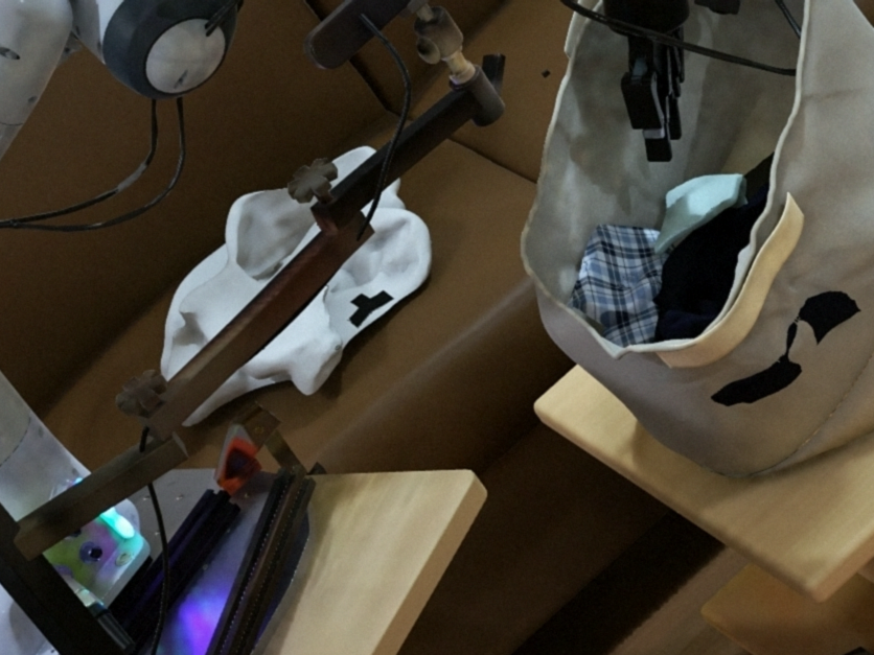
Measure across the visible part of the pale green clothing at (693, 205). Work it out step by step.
Actual size ≈ 8.7 cm
Endpoints: (662, 224), (743, 176)
Apparent size = √((743 − 662)² + (224 − 176)²) = 94 px
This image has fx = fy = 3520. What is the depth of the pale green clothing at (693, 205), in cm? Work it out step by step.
Depth = focal length × actual size / apparent size = 3520 × 8.7 / 94 = 325.8 cm
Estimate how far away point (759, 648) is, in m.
3.543
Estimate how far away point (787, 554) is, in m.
3.110
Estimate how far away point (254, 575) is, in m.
2.838
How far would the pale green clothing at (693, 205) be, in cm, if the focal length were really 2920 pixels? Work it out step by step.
Depth = focal length × actual size / apparent size = 2920 × 8.7 / 94 = 270.3 cm
